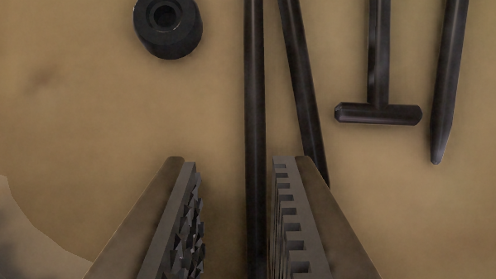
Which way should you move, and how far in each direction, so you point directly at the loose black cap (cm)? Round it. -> Go 2 cm to the left and 4 cm up.
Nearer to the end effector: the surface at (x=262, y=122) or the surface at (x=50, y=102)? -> I'd say the surface at (x=262, y=122).
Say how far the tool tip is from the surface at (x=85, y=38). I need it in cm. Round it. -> 6 cm from the fingertips.
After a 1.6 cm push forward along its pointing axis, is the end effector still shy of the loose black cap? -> Yes.
